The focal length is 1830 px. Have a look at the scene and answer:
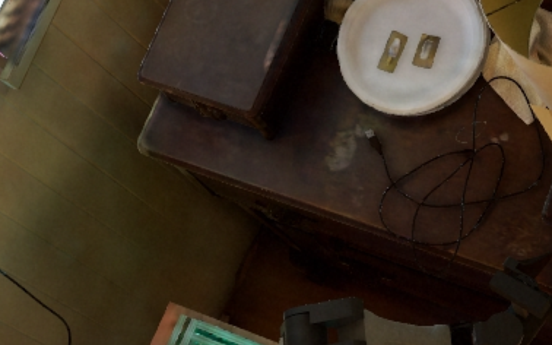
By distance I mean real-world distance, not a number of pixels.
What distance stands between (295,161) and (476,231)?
352 mm

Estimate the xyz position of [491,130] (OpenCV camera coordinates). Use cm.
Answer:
(35.7, -6.9, 301.8)

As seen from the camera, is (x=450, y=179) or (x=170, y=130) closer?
(x=450, y=179)

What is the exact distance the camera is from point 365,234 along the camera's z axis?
10.338 ft

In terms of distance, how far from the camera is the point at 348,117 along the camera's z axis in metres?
3.117

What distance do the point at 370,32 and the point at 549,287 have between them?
1.819ft

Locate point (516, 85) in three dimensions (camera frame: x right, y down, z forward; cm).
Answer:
(39.7, -14.4, 300.6)

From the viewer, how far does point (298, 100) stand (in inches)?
124.43

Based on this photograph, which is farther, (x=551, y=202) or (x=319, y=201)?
(x=319, y=201)

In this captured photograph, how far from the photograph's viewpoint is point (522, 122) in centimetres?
300.4

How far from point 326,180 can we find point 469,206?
0.258 meters

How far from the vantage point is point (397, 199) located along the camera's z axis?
9.960ft

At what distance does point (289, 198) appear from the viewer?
3105 mm

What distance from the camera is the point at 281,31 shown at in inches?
121.06

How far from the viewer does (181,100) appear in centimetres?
319.0

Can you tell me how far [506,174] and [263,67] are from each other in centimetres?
44.3

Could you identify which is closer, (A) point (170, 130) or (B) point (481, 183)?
(B) point (481, 183)
